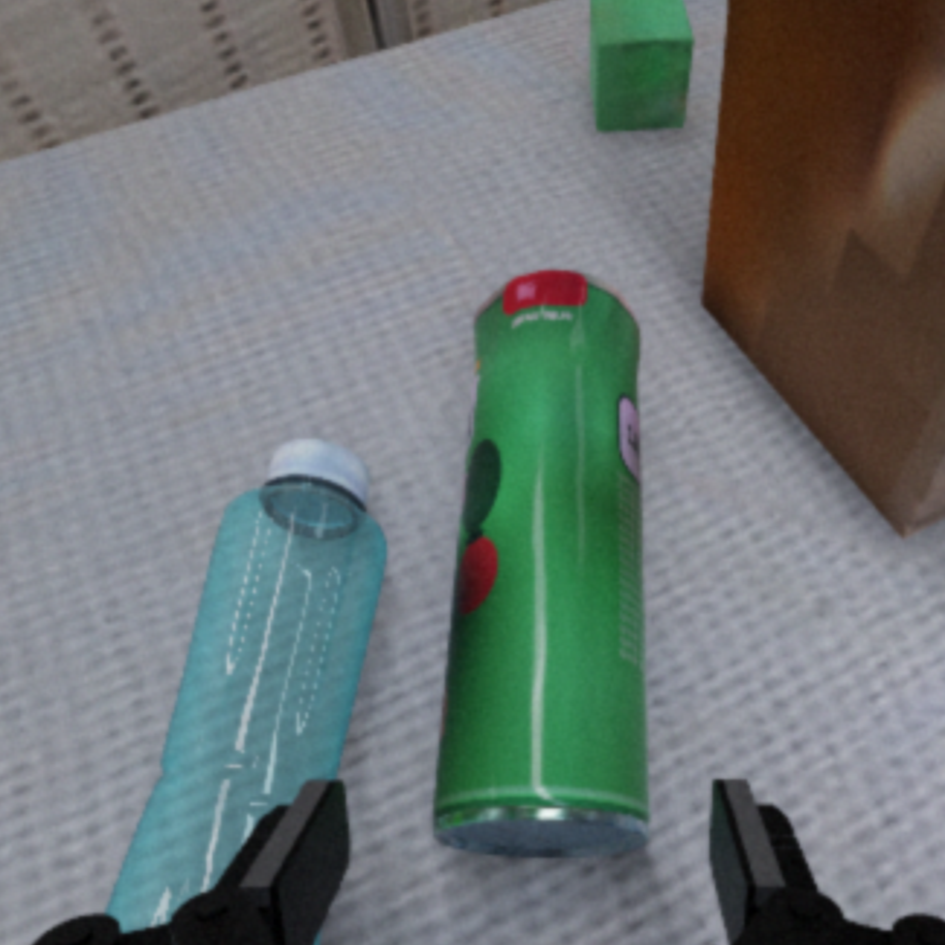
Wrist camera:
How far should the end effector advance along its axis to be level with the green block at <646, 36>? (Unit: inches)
About 13.2 inches
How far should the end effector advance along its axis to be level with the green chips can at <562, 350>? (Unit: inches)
About 6.0 inches
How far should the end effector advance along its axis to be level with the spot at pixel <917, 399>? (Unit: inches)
About 5.5 inches
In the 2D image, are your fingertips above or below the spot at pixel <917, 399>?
Below
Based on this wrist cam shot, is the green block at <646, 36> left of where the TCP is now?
No
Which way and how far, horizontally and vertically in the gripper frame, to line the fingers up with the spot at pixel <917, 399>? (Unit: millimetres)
131 millimetres to the right, 77 millimetres up
